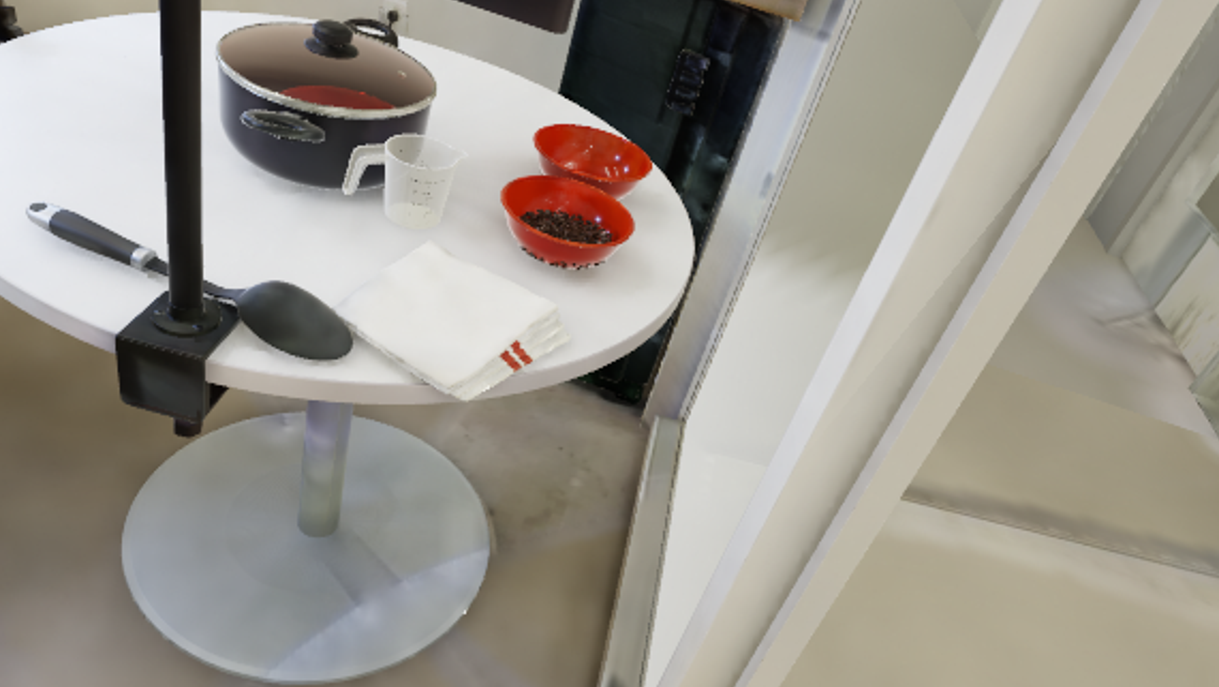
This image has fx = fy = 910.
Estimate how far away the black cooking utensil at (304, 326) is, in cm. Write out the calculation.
Actual span ≈ 12.8 cm
Edges: (229, 288), (350, 349)
Span in the image = √((350 - 229)² + (349 - 288)²) = 136 px
Distance = focal length · actual span / span in the image = 910 · 12.8 / 136 = 85.6 cm
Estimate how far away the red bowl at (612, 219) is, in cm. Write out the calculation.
Actual span ≈ 14.8 cm
Edges: (500, 201), (622, 241)
Span in the image = √((622 - 500)² + (241 - 201)²) = 128 px
Distance = focal length · actual span / span in the image = 910 · 14.8 / 128 = 105.2 cm
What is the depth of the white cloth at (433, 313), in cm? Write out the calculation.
Actual span ≈ 18.2 cm
Edges: (367, 280), (529, 363)
Span in the image = √((529 - 367)² + (363 - 280)²) = 182 px
Distance = focal length · actual span / span in the image = 910 · 18.2 / 182 = 91.0 cm
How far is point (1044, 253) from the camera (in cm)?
52.7
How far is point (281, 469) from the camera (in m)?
1.643
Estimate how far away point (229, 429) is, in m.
1.697
